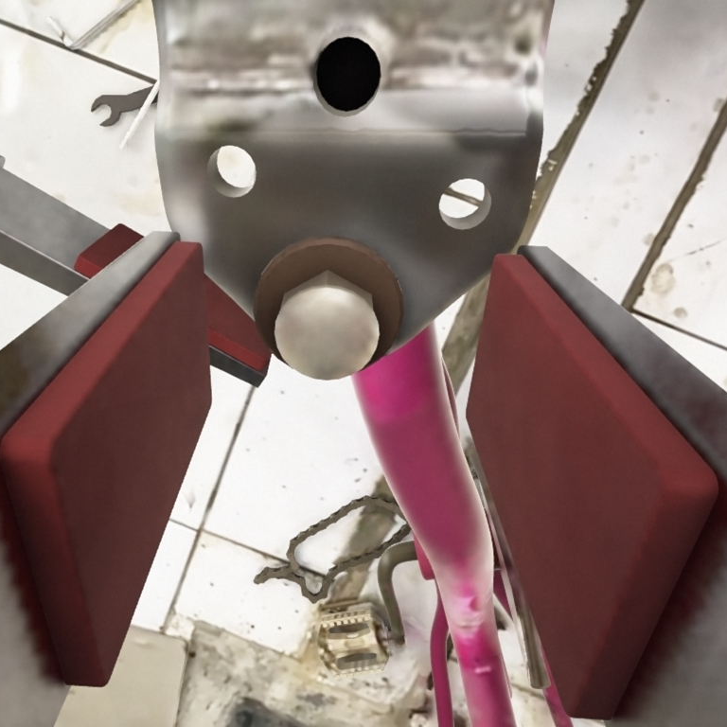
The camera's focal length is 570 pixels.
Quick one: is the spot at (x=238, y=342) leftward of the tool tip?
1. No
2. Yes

2

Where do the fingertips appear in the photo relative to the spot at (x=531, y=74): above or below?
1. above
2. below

2

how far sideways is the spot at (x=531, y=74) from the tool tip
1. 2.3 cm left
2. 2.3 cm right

2

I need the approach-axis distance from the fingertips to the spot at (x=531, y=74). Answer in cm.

1.5 cm

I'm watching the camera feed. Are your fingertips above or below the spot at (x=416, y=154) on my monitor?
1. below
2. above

1

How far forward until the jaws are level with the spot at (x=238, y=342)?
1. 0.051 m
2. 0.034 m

2

